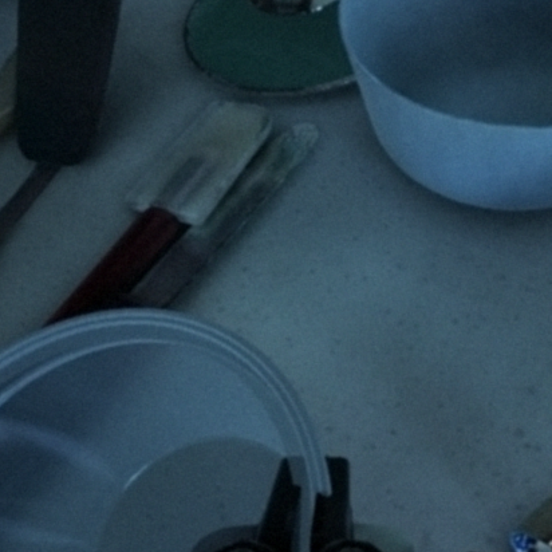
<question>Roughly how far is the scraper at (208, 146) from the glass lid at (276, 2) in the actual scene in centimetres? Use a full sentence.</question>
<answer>As the crow flies, the scraper at (208, 146) to the glass lid at (276, 2) is 10.7 cm.</answer>
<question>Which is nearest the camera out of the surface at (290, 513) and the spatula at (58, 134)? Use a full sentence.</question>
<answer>Comparing the surface at (290, 513) with the spatula at (58, 134), the nearer to the camera is the surface at (290, 513).</answer>
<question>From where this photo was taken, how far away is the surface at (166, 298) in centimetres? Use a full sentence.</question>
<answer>From the viewpoint of this photo, the surface at (166, 298) is 25.1 cm away.</answer>
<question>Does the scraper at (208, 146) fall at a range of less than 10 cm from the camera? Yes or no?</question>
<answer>No</answer>
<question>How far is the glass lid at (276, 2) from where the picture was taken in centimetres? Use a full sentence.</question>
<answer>In camera coordinates, the glass lid at (276, 2) has a depth of 34.2 cm.</answer>
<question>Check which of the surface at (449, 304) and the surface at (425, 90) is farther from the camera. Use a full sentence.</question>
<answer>Ranking the surface at (449, 304) and the surface at (425, 90) by depth, the farther comes out as the surface at (425, 90).</answer>
